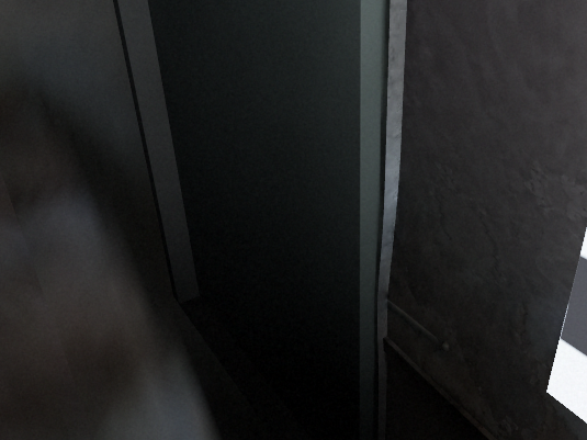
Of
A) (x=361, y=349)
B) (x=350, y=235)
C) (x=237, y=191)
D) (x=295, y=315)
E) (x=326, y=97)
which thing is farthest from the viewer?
(x=237, y=191)

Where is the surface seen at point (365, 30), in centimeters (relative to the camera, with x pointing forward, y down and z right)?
(144.1, -49.6, 19.0)

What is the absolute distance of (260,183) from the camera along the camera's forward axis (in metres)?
2.297

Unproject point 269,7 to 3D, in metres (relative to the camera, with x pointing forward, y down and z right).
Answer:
(1.815, -0.695, -0.078)

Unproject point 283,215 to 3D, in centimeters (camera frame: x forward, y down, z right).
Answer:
(218.8, -1.7, -3.9)

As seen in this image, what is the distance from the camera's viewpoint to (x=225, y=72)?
2283 millimetres

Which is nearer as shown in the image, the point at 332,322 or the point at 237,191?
the point at 332,322

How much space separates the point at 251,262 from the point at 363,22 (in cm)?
148.6

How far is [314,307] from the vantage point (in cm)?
218.6

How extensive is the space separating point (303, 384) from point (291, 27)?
1.590m

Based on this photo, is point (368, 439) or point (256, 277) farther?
point (256, 277)

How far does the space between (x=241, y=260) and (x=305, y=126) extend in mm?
1128

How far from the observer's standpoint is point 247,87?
2138 millimetres

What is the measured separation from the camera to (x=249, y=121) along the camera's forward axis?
2212 millimetres

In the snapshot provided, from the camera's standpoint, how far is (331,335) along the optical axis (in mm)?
2117

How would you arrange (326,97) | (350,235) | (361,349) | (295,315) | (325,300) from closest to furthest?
(326,97) → (350,235) → (361,349) → (325,300) → (295,315)

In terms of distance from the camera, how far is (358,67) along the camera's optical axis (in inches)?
58.61

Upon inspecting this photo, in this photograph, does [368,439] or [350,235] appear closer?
[350,235]

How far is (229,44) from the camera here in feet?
7.104

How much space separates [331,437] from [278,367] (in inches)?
19.30

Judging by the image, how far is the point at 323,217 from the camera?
190.6 cm

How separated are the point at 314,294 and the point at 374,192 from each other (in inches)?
24.53

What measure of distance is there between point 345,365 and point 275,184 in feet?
2.472
